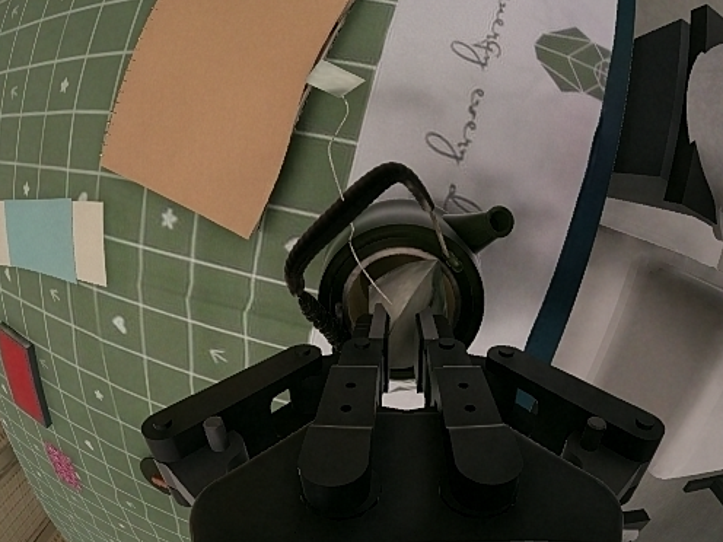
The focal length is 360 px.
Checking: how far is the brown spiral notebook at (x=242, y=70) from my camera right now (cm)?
18.7 centimetres
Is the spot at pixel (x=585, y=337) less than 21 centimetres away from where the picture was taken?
No
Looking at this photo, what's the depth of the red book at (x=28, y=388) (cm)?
28.8 centimetres
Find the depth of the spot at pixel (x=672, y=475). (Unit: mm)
228 millimetres
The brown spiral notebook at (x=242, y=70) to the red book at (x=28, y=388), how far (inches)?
16.8 inches
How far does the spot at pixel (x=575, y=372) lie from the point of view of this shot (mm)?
416 millimetres
